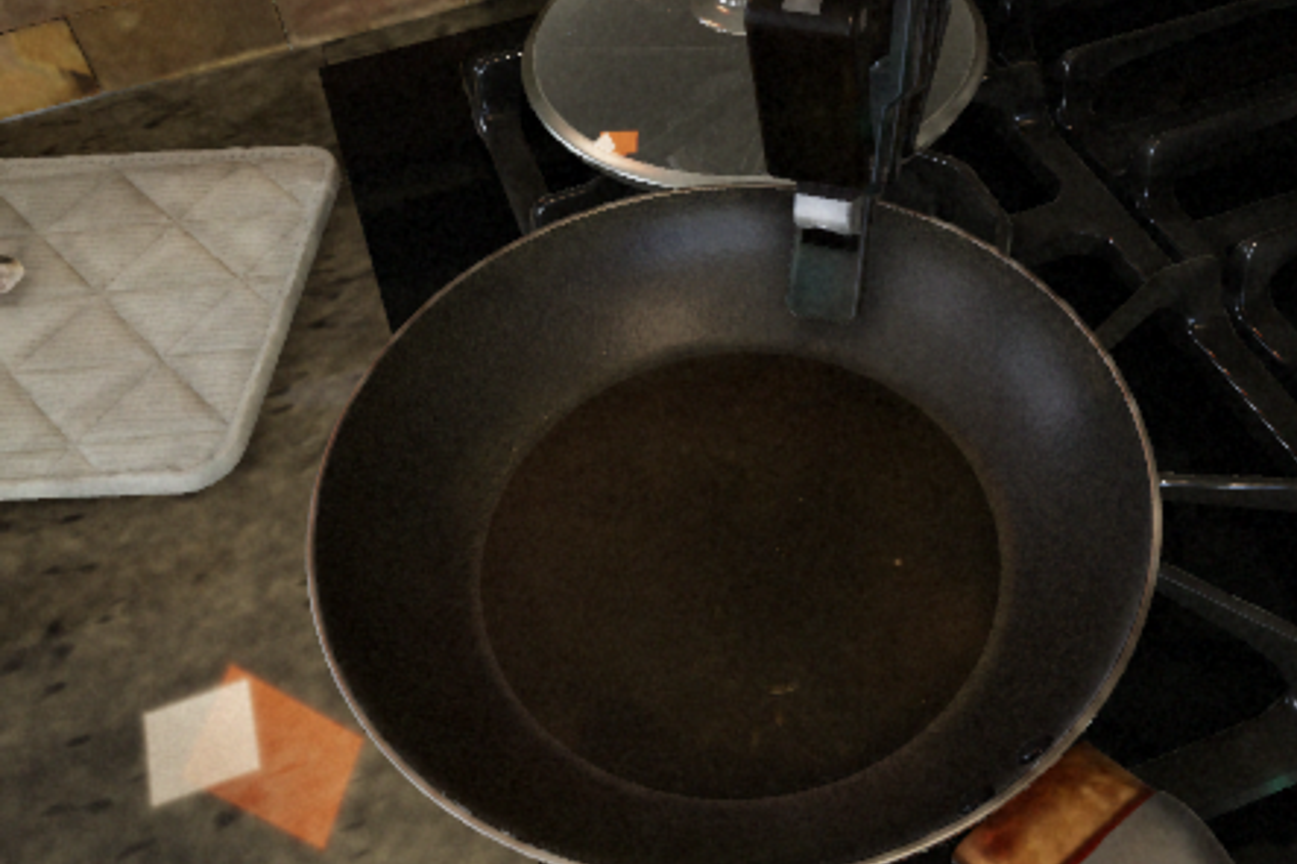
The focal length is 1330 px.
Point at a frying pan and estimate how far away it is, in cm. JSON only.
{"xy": [613, 560], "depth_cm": 34.8}
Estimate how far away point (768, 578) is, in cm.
34.2
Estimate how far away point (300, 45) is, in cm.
69.9
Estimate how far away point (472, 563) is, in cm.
34.9
